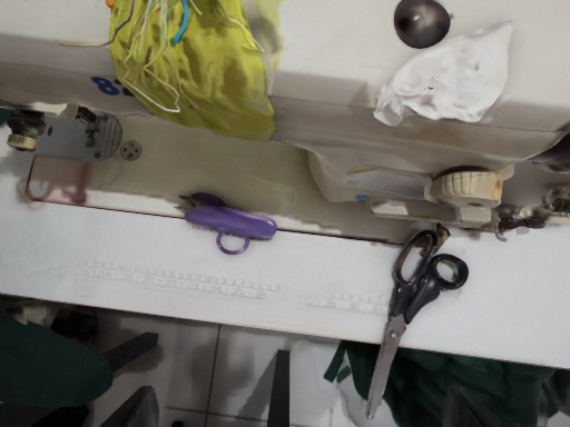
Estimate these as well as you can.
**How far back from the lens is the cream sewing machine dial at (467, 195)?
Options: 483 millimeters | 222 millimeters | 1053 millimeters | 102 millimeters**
222 millimeters

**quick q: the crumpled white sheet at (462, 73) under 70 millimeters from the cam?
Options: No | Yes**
No

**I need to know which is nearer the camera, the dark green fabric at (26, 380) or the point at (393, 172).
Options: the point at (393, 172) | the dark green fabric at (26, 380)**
the point at (393, 172)

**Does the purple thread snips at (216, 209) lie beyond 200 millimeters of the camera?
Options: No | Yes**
Yes

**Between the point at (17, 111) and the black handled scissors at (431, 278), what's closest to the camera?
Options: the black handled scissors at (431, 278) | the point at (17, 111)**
the point at (17, 111)

